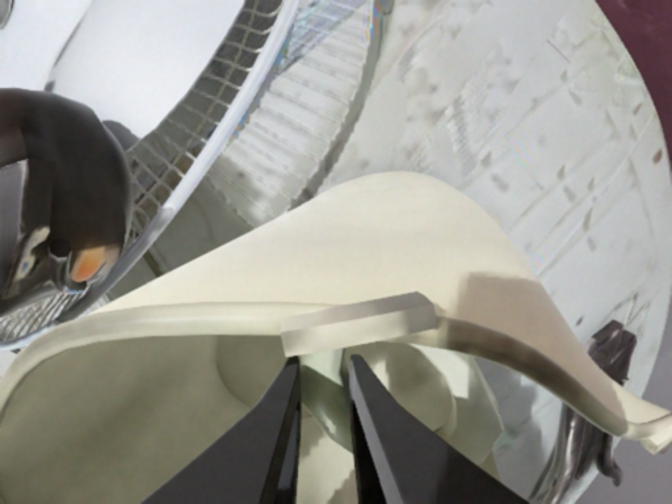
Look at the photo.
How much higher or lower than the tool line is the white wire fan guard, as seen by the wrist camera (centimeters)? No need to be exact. Up 9 centimetres
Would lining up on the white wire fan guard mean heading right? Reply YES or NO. NO
